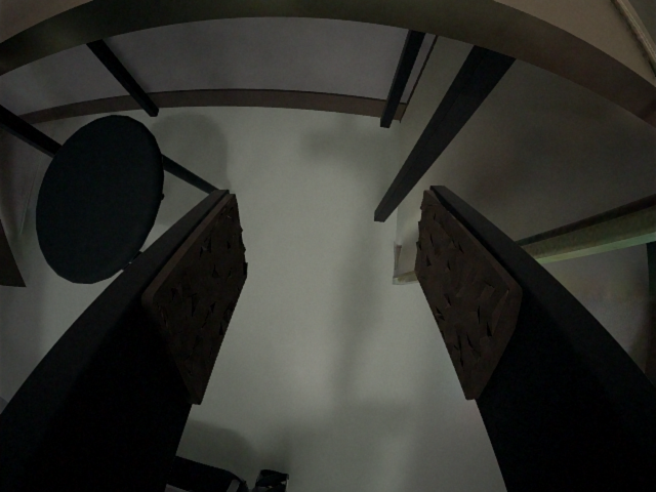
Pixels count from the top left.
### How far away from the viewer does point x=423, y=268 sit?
7.7cm, roughly.

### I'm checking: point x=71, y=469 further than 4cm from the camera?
no

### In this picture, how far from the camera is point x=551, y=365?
Approximately 2.8cm.

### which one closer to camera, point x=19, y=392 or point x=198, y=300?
Point x=19, y=392, it seems.

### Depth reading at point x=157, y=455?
That's 3.4cm.

